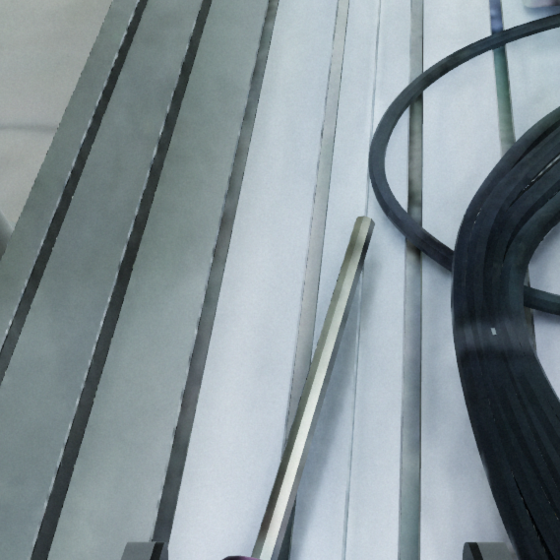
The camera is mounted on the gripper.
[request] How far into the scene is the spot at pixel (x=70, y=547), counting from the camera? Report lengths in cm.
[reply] ~21.2 cm
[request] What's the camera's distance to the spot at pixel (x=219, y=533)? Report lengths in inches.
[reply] ~8.2 in
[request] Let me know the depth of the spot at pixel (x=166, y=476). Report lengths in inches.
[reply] ~8.7 in
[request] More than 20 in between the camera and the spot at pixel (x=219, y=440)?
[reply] Nope
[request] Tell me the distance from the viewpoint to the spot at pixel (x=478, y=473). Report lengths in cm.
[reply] ~20.5 cm
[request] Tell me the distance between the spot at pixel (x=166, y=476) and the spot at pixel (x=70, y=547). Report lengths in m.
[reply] ~0.028 m
